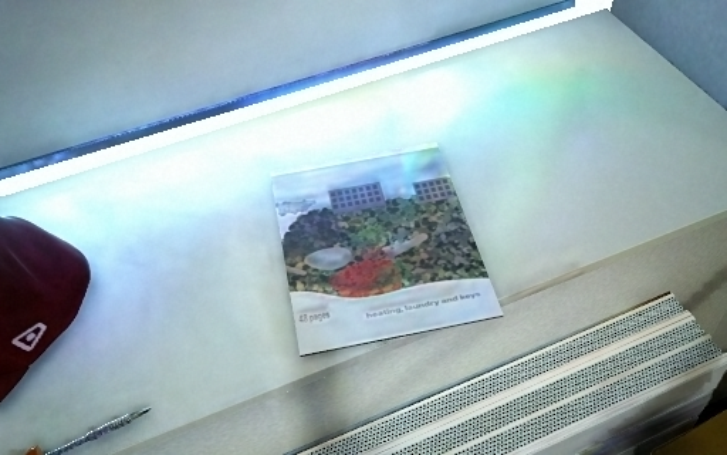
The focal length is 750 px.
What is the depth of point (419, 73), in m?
1.085
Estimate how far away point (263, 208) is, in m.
0.927
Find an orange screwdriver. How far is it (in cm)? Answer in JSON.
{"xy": [97, 431], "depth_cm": 72.1}
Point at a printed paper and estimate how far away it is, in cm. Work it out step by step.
Pixel: (348, 243)
Edge pixels: (285, 264), (469, 227)
Span in pixels = √((469 - 285)² + (264 - 227)²) = 188 px
Actual span ≈ 21.8 cm
Depth = focal length × actual span / span in pixels = 750 × 21.8 / 188 = 87.0 cm
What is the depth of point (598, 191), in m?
0.914
